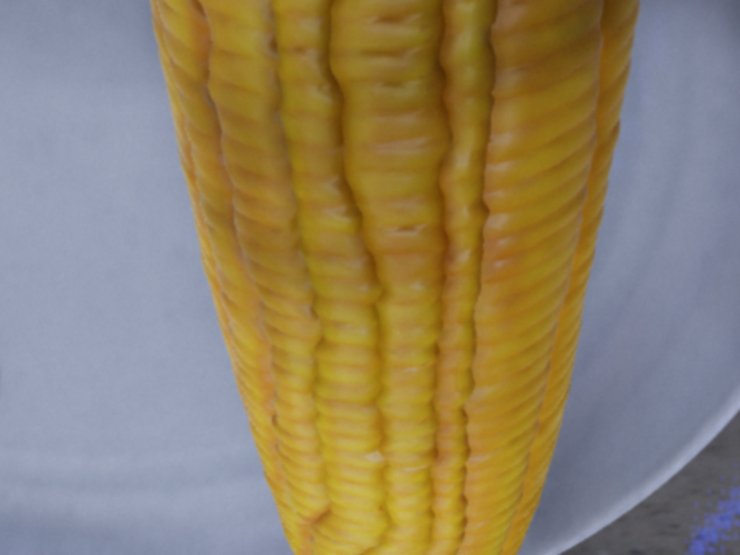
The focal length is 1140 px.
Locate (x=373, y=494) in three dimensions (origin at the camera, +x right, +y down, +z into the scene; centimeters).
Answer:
(0.0, 2.8, 14.8)

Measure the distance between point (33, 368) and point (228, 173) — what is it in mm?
100

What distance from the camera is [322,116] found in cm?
10.2

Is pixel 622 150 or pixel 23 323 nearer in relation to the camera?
pixel 622 150

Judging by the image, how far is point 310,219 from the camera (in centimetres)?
11.2

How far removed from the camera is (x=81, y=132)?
0.167 m

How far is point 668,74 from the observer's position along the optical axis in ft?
0.506

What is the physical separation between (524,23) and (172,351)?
0.118 metres

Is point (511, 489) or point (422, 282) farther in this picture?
point (511, 489)

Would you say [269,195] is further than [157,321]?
No

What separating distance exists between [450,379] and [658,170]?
55mm

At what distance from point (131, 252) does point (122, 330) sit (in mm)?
18

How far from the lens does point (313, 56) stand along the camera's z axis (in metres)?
0.098

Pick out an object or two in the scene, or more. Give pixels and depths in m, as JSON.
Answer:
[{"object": "yellow corn", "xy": [356, 170], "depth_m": 0.106}]

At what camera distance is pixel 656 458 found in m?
0.185

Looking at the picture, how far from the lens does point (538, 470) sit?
16.1 centimetres

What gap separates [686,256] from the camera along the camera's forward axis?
0.562 feet

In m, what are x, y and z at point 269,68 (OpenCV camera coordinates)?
(-0.009, -0.019, 0.101)
